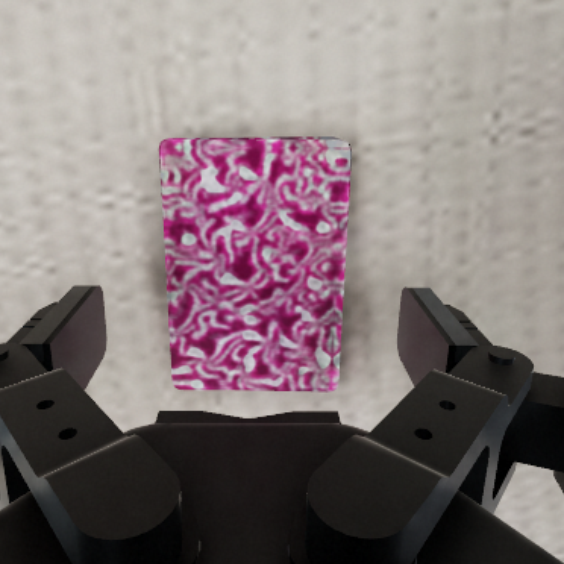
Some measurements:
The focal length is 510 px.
<question>At what distance from the camera does the pink patterned cards at (276, 220) appear in centimetres? Return JSON.</question>
<answer>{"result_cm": 16.2}</answer>
<question>narrower than 3 cm, the pink patterned cards at (276, 220)? Return JSON.</question>
<answer>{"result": false}</answer>
<question>I'd like the real length of the pink patterned cards at (276, 220), please. [centimetres] Return JSON.</question>
<answer>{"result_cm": 8.7}</answer>
